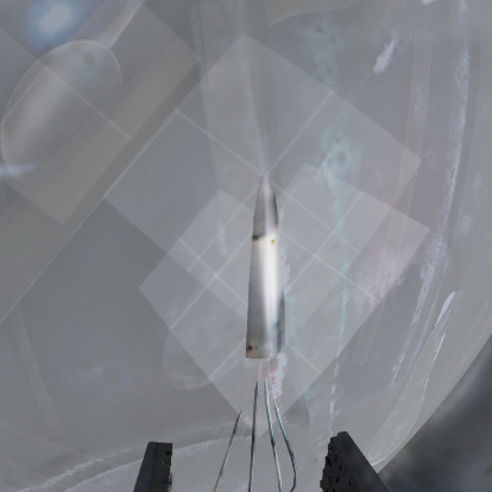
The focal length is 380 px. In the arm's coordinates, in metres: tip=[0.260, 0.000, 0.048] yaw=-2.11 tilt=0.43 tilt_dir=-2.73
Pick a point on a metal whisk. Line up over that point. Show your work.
Metal whisk: pixel (264, 344)
Going straight down, the gripper lands at: (221, 423)
Gap right in the picture: about 0.012 m
Gap up in the picture: about 0.035 m
Picture right, in the arm's axes = (cos(yaw), sin(yaw)) = (cos(-2.11), sin(-2.11)) = (-0.513, -0.858)
Picture up, in the arm's axes = (-sin(yaw), cos(yaw)) = (0.858, -0.513)
Move = gap right * picture right + gap up * picture up = 0.012 * (-0.513, -0.858) + 0.035 * (0.858, -0.513) = (0.024, -0.028) m
Goal = tip + move = (0.260, 0.000) + (0.024, -0.028) = (0.284, -0.028) m
Length of the move = sqrt(0.024^2 + (-0.028)^2) = 0.037 m
Lined up before moving (within 0.02 m)? 0.037 >= 0.02, so no
